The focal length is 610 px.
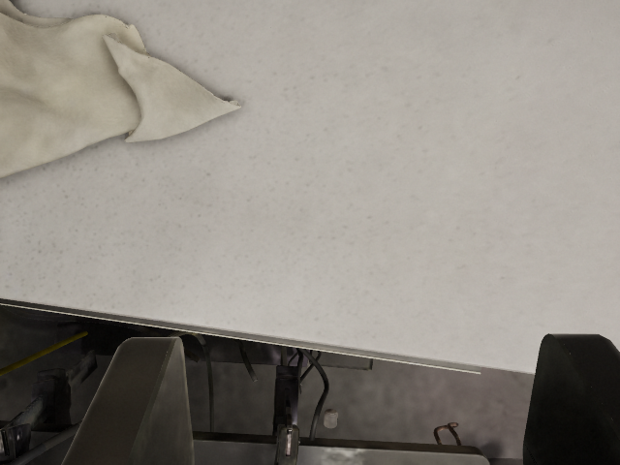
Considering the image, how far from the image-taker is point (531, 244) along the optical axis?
18.18 inches

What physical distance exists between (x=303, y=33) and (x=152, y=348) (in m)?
0.41

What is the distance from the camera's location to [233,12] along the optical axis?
0.44 metres

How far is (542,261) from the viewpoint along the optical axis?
1.519 feet

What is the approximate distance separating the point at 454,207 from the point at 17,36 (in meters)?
0.33

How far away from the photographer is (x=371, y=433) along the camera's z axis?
1351mm

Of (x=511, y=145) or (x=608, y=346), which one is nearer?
(x=608, y=346)

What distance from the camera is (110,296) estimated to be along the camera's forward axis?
1.465 ft

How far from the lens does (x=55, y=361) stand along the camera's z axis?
4.279ft

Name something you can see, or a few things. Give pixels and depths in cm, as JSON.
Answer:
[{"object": "cream cloth", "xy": [46, 66], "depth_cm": 41.3}]

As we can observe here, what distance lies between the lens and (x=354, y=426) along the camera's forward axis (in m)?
1.35

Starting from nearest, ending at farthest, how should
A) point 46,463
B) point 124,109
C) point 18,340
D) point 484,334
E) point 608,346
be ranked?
point 608,346, point 124,109, point 484,334, point 46,463, point 18,340

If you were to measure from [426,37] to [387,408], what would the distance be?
1050mm

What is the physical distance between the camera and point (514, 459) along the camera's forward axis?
4.505ft

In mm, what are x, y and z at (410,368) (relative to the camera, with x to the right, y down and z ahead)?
(221, 299, 1348)

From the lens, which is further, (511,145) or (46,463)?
(46,463)

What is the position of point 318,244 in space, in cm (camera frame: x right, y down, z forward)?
(0.6, 0.9, 45.3)

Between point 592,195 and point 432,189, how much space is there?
0.12 m
